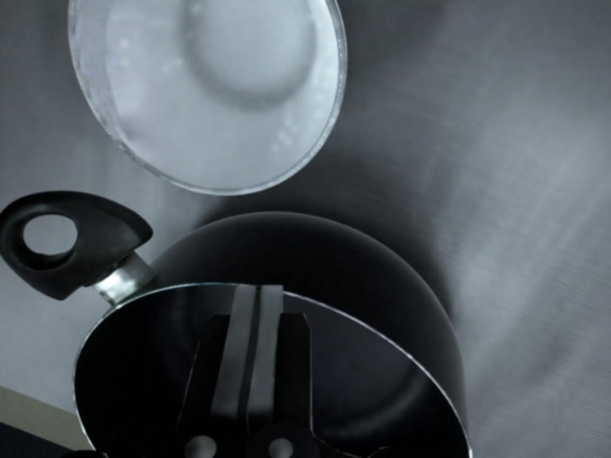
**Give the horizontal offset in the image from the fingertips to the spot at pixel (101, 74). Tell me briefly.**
Looks like 0.091 m to the left.

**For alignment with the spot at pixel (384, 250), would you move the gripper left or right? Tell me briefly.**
Right, no doubt.

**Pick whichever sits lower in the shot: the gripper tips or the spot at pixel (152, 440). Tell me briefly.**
The spot at pixel (152, 440) is lower in the shot.

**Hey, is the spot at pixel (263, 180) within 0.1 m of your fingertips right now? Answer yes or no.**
No.

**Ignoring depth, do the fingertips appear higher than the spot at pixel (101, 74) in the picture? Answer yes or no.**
No.

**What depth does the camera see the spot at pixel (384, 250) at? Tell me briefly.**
0.311 m, roughly.

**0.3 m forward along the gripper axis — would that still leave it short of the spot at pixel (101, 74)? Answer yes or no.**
No.

